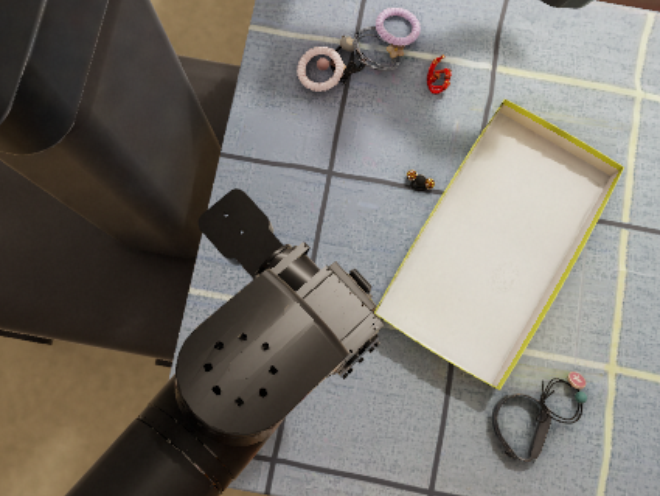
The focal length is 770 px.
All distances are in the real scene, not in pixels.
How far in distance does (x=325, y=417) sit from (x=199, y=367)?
39.7cm

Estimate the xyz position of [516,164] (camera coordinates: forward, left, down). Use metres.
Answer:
(0.886, -0.216, -0.097)

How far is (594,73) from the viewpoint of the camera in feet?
2.970

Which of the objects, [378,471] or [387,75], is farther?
[387,75]

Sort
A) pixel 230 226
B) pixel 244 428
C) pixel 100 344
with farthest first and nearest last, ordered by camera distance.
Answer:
pixel 100 344
pixel 230 226
pixel 244 428

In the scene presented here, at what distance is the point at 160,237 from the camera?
995 mm

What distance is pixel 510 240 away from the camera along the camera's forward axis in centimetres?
87.0

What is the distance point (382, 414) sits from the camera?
839 mm

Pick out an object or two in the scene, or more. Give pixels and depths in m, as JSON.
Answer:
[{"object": "shallow rectangular box", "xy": [500, 240], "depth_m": 0.870}, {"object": "purple spiral hair tie", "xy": [412, 17], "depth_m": 0.912}, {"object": "black hair tie", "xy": [581, 383], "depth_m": 0.831}, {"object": "black fitness band", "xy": [541, 439], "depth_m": 0.814}, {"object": "pink spiral hair tie", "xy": [306, 58], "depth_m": 0.903}]

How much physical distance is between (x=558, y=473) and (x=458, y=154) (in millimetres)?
364

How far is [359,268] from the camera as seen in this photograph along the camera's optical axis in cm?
86.8

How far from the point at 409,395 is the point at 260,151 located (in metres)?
0.322

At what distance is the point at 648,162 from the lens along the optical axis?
885mm

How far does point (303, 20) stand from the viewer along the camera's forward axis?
0.923 metres

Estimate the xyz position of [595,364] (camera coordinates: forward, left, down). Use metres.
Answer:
(0.845, -0.290, 0.127)

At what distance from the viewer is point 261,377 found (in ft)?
1.539

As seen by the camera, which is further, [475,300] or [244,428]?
[475,300]

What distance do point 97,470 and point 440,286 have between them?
0.473 metres
